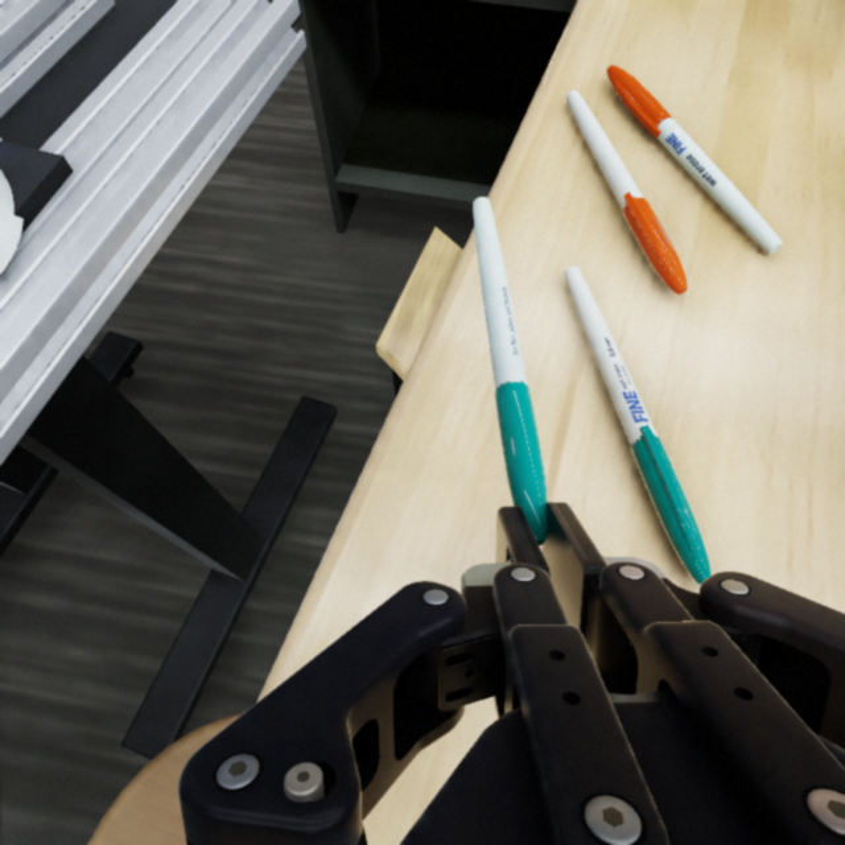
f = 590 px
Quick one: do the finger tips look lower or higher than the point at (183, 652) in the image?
Higher

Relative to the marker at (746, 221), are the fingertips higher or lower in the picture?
Lower

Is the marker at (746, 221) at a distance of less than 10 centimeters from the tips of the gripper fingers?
No

